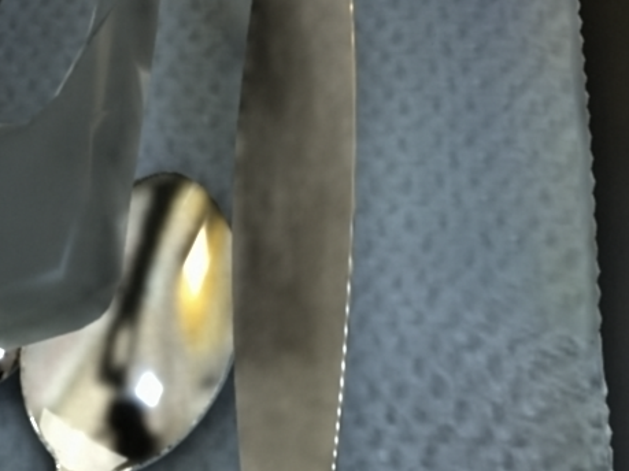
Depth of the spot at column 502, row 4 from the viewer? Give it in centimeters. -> Around 18.1 cm.
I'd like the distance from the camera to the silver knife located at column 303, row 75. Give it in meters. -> It's roughly 0.131 m from the lens.
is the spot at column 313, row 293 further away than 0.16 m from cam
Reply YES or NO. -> NO.
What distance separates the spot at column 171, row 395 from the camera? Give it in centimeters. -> About 15.0 cm.
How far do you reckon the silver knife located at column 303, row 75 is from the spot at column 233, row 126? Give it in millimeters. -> Close to 48 mm.
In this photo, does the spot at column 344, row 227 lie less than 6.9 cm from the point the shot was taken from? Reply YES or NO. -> NO.
